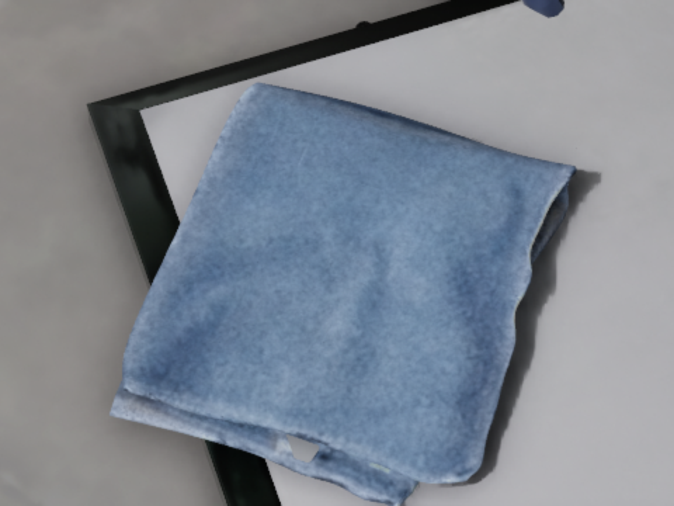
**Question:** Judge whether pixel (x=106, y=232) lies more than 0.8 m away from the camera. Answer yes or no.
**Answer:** Yes.

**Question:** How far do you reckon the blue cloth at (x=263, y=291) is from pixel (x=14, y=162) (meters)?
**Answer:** 0.13 m.

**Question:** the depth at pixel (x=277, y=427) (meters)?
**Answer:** 1.27 m.

